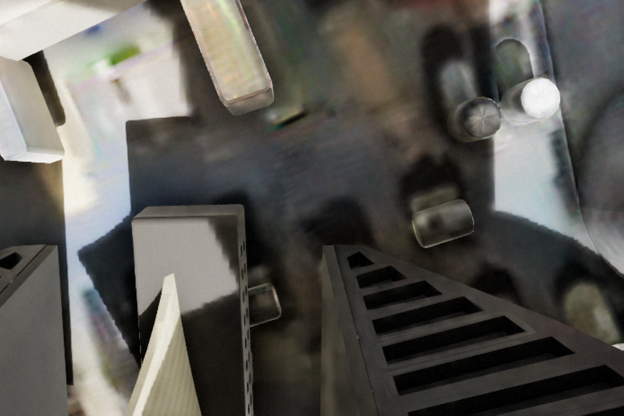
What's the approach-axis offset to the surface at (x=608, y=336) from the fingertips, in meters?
~0.014 meters
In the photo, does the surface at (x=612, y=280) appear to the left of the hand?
Nope
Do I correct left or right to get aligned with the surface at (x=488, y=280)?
Right
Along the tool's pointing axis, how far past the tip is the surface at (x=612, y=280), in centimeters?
~1.6 centimeters
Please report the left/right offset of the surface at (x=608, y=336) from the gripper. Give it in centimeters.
5.0 centimeters to the right
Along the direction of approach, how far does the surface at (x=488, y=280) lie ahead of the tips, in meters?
~0.016 meters
